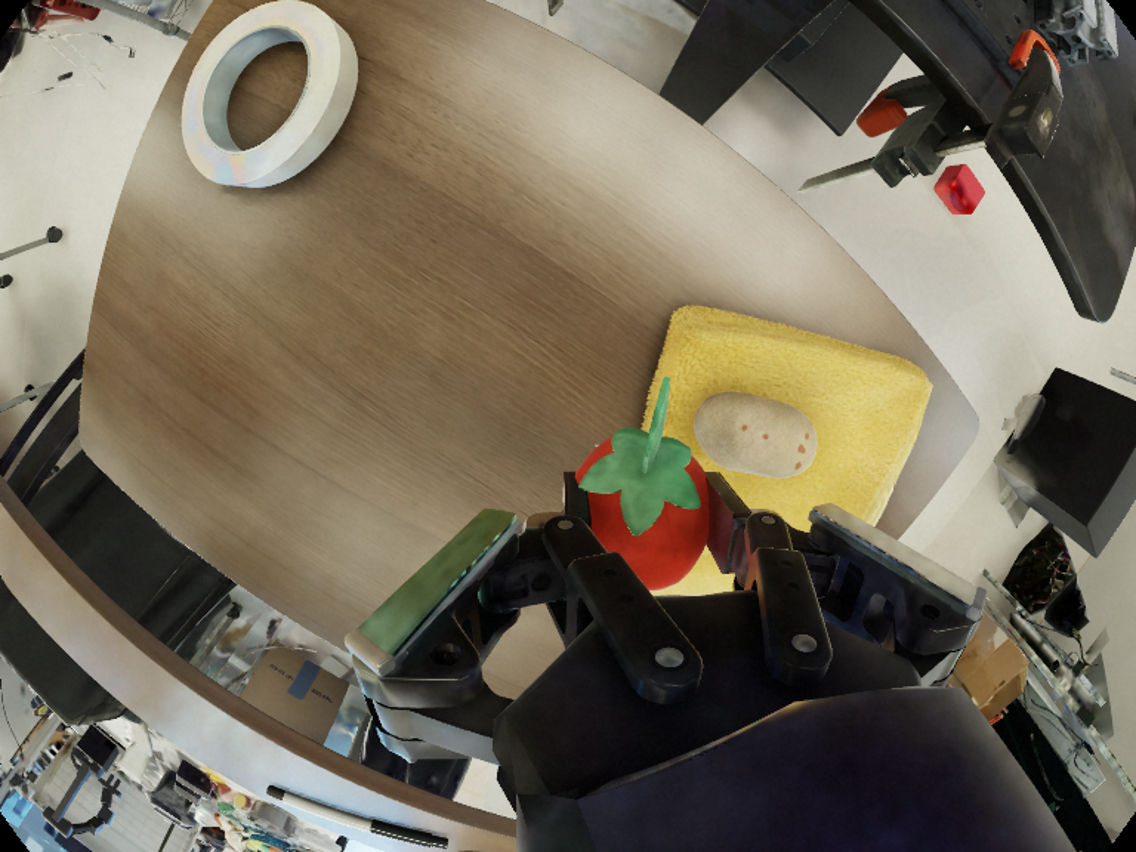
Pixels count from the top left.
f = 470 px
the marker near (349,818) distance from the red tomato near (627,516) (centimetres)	30
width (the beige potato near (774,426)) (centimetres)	4
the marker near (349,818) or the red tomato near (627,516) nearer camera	red tomato
